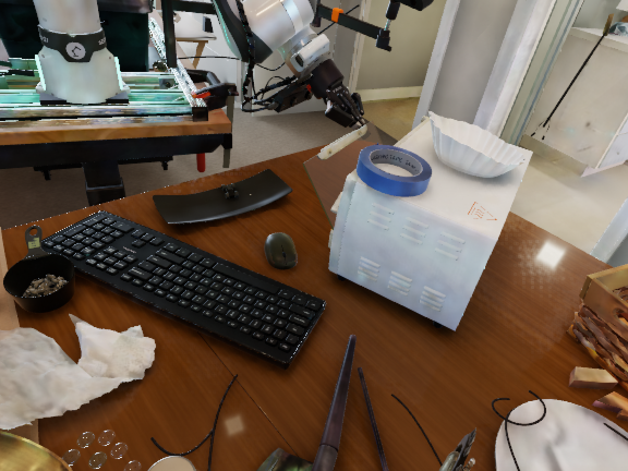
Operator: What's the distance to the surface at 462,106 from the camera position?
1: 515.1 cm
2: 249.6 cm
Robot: 2: 249.6 cm
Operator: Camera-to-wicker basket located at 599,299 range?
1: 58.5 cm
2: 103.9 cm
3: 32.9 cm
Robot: 1: 58.5 cm
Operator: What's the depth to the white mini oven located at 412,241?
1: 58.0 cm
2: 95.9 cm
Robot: 1: 58.0 cm
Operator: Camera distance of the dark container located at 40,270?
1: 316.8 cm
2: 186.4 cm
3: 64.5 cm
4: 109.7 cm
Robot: 3: 64.5 cm
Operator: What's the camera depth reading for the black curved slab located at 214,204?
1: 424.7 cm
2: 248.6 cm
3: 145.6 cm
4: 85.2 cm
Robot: 4: 85.2 cm
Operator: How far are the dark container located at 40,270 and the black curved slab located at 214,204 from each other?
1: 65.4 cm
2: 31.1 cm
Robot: 2: 31.1 cm
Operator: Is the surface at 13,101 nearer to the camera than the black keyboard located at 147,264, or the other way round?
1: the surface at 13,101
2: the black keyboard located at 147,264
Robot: 2: the black keyboard located at 147,264
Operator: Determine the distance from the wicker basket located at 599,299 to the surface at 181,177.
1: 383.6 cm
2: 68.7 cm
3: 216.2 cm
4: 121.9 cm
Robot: 3: 216.2 cm
